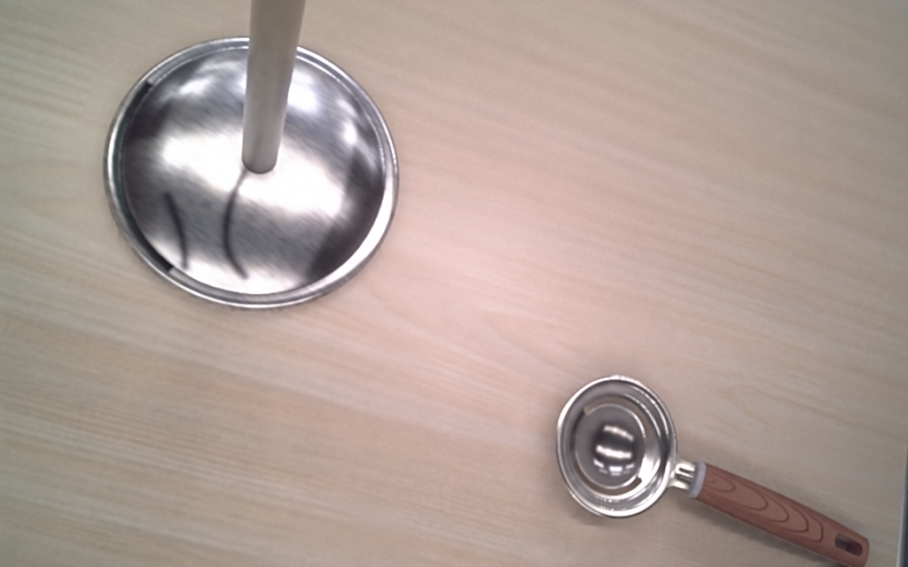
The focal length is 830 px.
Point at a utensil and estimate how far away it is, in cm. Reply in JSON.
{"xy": [604, 447], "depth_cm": 45.5}
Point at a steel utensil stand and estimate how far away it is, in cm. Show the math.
Location: (289, 223)
Opposite edges: (171, 54), (330, 293)
Apparent size = √((330 - 171)² + (293 - 54)²) = 287 px
Real size ≈ 14.9 cm
Depth = focal length × real size / apparent size = 830 × 14.9 / 287 = 43.1 cm
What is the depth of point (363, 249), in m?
0.437
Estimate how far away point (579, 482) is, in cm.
43.0
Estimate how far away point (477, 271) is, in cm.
45.7
